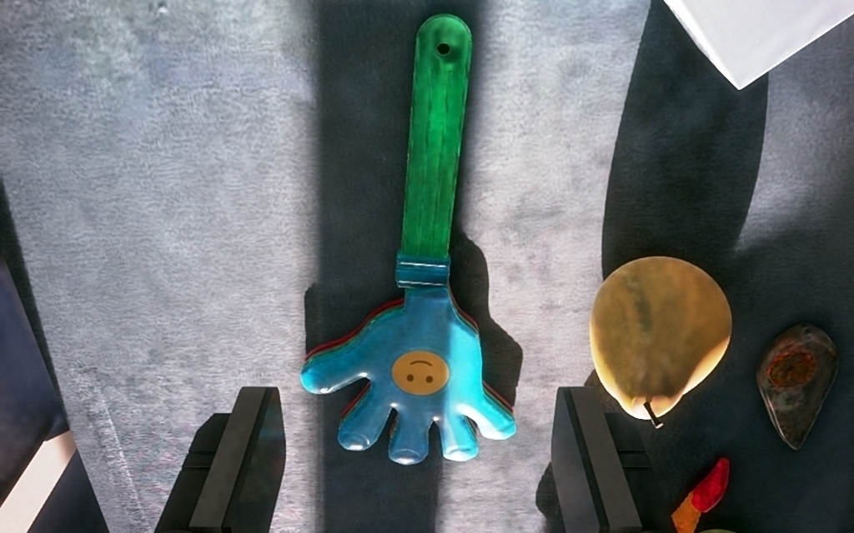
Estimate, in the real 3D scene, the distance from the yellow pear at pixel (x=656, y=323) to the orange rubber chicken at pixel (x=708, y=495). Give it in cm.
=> approximately 18.5 cm
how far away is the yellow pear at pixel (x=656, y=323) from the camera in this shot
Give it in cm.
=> approximately 33.6 cm
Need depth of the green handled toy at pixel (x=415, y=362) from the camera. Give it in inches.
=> approximately 15.8 in
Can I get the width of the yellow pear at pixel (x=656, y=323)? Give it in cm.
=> approximately 6.8 cm
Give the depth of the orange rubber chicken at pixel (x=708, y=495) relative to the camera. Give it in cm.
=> approximately 45.7 cm
